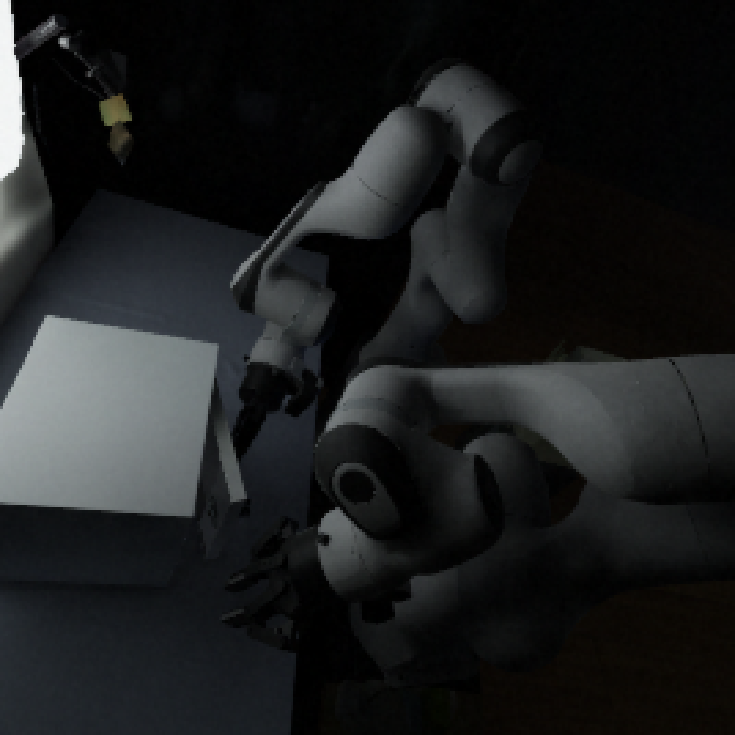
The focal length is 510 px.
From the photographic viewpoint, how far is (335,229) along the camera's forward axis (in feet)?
2.292

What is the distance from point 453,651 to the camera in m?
0.833

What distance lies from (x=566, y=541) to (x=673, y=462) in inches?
8.13

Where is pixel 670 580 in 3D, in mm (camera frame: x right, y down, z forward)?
(289, 186, 551)

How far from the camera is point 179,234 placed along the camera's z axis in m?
1.192

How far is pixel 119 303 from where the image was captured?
102.2 cm

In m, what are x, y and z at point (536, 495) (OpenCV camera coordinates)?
(0.193, 0.128, 0.640)

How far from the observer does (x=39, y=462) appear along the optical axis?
57.8cm

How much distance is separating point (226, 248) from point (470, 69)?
774mm

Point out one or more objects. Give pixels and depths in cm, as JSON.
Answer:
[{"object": "white cabinet", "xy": [130, 475], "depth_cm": 60.9}]

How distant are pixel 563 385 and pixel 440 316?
582mm

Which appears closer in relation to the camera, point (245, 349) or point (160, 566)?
point (160, 566)

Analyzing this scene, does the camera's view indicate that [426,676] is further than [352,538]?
Yes

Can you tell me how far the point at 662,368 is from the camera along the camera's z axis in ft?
1.338

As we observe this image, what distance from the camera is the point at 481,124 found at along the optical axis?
602 mm

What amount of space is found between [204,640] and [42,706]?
0.191 metres

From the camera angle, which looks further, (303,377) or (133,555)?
(303,377)

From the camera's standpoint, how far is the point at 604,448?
409 mm
